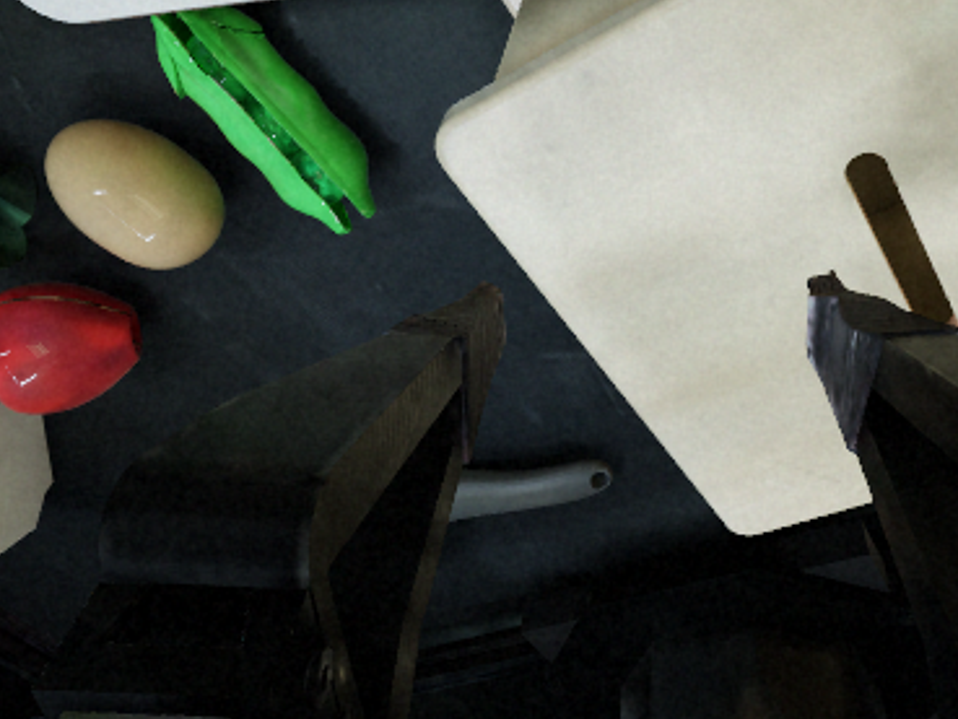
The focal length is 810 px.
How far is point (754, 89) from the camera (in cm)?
15.2
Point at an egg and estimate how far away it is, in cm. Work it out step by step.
Position in the image: (110, 162)
Edge pixels: (95, 241), (171, 140)
Apparent span = sqrt((171 - 95)^2 + (241 - 140)^2) = 126 px
Actual span: about 4.2 cm
Distance = focal length * actual span / apparent span = 810 * 4.2 / 126 = 27.0 cm
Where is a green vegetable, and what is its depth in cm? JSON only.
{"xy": [227, 115], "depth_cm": 26.1}
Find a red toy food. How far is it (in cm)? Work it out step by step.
Position in the image: (81, 338)
Edge pixels: (59, 298), (59, 412)
Apparent span = 412 - 298 = 114 px
Actual span: about 4.5 cm
Distance = focal length * actual span / apparent span = 810 * 4.5 / 114 = 32.0 cm
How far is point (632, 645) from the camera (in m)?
0.416
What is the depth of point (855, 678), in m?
0.386
